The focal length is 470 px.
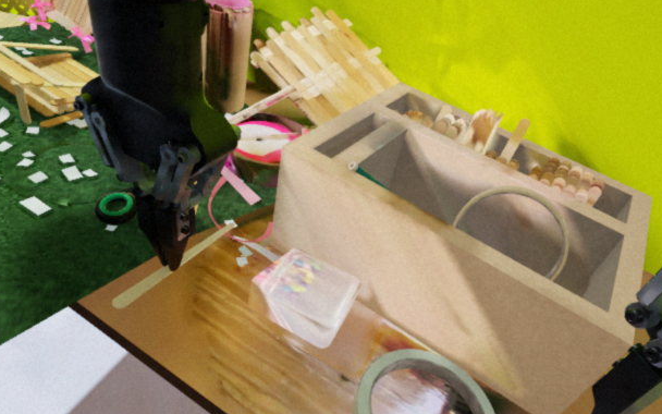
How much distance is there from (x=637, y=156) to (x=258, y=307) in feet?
1.201

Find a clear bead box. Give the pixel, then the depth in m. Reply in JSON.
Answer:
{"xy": [313, 306], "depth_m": 0.328}

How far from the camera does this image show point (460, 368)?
33.0 cm

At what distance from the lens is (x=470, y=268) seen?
29.6 centimetres

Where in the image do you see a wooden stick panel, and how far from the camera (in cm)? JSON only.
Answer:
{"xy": [318, 68], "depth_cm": 50.3}

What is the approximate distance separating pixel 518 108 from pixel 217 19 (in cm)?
31.1

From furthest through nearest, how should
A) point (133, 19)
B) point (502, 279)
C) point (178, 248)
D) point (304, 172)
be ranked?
point (304, 172) > point (178, 248) > point (502, 279) > point (133, 19)

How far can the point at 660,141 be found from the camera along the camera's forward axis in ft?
1.338

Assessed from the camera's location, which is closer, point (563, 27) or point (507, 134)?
point (563, 27)

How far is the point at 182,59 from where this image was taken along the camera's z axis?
0.224m

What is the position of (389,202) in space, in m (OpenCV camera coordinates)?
(0.039, -0.003, 0.313)

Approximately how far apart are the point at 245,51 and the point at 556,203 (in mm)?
344

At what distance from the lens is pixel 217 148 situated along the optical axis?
23.9cm

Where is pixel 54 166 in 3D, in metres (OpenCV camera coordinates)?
(-0.237, -0.035, 0.408)

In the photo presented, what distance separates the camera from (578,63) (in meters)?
0.406

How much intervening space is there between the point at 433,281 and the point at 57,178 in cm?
31.9

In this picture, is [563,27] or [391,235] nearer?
[391,235]

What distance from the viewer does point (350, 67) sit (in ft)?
1.682

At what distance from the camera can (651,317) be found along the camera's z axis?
0.156 metres
